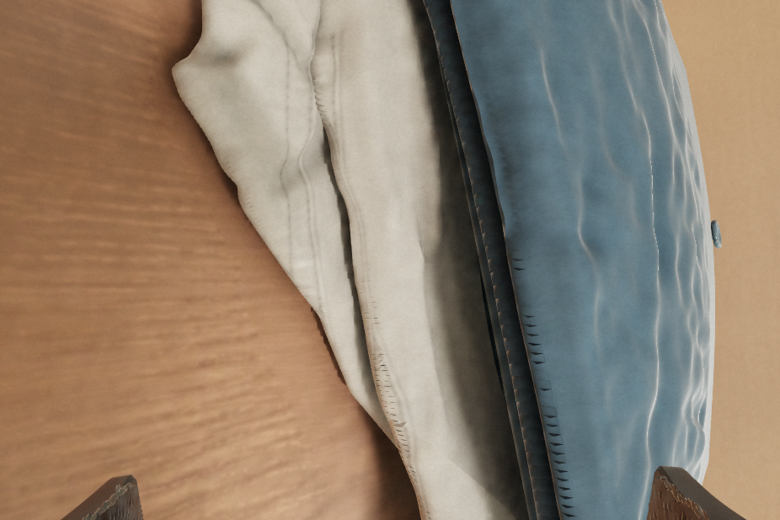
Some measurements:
**Question:** Compute the distance from the fingertips to the spot at pixel [141, 53].
**Answer:** 5.9 inches

